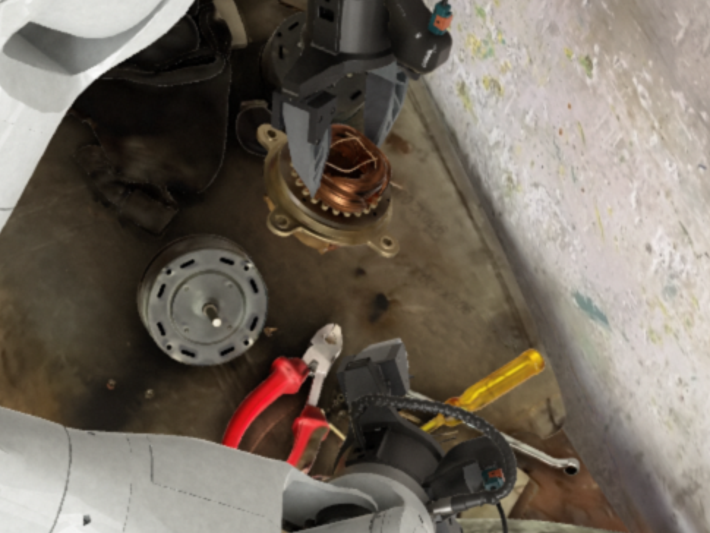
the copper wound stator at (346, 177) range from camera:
220 centimeters
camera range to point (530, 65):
230 centimeters
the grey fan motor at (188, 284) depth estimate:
220 centimeters
